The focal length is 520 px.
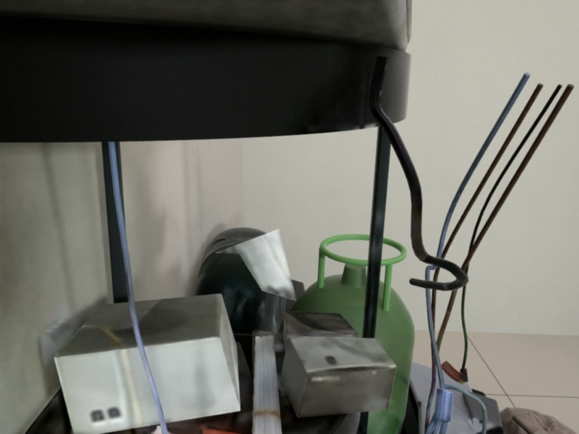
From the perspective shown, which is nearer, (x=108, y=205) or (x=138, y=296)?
(x=108, y=205)

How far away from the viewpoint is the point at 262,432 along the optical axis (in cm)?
36.8

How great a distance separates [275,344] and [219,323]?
103 millimetres

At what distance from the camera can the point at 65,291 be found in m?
0.43

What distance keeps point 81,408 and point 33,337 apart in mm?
73

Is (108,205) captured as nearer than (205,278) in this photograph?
Yes

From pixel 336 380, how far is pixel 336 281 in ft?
1.96

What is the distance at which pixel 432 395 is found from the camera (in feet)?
1.63

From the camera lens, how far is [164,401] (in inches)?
14.22

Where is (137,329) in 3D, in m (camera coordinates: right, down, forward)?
(-0.093, 0.069, 0.313)

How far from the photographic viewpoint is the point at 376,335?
889 mm

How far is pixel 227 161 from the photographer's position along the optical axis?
132.6cm

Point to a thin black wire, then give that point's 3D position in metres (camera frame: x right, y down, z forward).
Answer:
(479, 218), at (0.169, 0.001, 0.458)

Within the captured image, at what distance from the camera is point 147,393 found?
0.36 metres

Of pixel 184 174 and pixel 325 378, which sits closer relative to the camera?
pixel 325 378

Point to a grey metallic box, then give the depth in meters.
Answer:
(305, 378), 0.384 meters

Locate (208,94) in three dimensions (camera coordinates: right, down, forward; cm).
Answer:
(-3.5, -5.3, 22.2)

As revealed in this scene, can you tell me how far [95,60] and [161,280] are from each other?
21.82 inches

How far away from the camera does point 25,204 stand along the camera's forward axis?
1.208 ft
